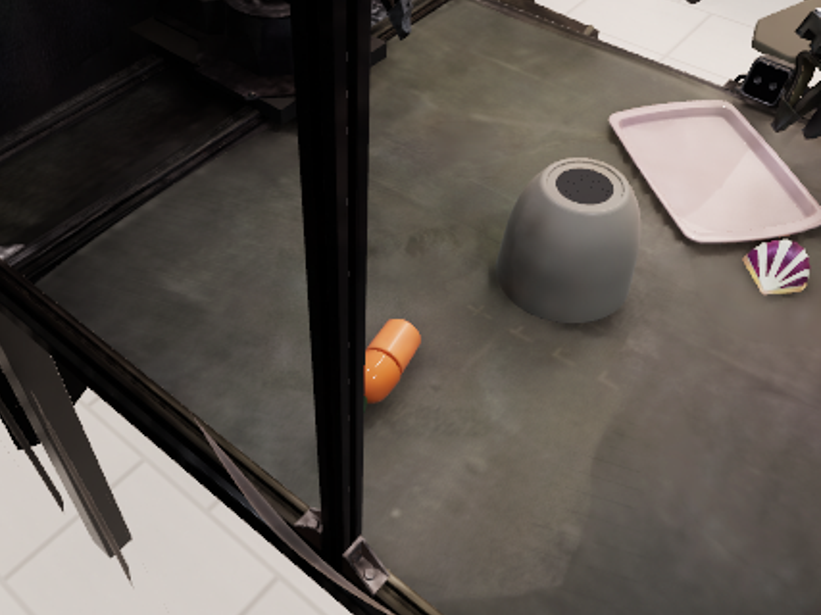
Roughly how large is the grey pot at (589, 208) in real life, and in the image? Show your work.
Real size ≈ 14.5 cm
Edges: (551, 320), (592, 159)
Size in pixels = sqrt((592 - 551)^2 + (320 - 159)^2) = 166 px
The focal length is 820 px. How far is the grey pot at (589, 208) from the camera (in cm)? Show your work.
Depth = focal length * real size / size in pixels = 820 * 14.5 / 166 = 71.6 cm
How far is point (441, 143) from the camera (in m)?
0.92
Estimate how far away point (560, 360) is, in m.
0.71
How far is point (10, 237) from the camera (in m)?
0.83
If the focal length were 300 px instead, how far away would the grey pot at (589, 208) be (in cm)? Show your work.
Depth = focal length * real size / size in pixels = 300 * 14.5 / 166 = 26.2 cm
